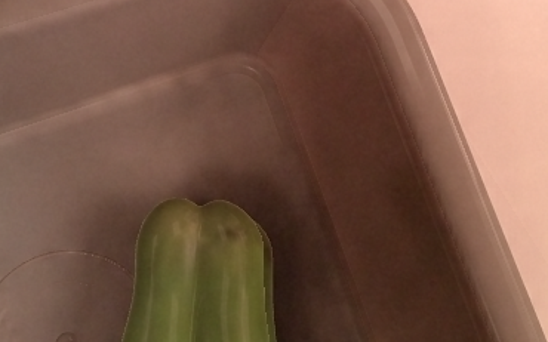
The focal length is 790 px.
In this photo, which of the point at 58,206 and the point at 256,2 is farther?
the point at 58,206

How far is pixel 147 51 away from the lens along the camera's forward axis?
22.7 centimetres

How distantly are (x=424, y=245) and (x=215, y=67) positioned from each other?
9.7cm

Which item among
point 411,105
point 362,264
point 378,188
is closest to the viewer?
point 411,105

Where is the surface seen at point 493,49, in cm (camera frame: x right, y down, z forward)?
(5.4, -3.0, 19.4)

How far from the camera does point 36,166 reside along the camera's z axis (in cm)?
24.9

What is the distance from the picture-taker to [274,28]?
227 millimetres

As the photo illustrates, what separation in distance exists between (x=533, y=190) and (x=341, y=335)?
0.083 metres

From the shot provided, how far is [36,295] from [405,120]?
0.423 ft

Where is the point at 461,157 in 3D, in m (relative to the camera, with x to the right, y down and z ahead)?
(0.043, -0.003, 0.184)

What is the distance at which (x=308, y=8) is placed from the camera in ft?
0.671

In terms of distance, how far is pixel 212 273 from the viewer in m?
0.213

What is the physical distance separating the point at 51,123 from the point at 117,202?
34mm

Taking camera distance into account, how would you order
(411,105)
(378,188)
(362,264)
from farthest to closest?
1. (362,264)
2. (378,188)
3. (411,105)

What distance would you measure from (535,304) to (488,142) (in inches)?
1.53

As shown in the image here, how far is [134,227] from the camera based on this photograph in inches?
9.72

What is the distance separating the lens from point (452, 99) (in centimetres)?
19.2

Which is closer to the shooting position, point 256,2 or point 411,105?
point 411,105

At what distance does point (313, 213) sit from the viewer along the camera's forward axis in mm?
250

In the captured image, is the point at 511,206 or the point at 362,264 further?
the point at 362,264

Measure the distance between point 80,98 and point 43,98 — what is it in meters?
0.014

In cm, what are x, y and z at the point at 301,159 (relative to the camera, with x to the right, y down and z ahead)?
(0.9, -0.4, 25.1)

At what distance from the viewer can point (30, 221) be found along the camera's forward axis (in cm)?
24.6
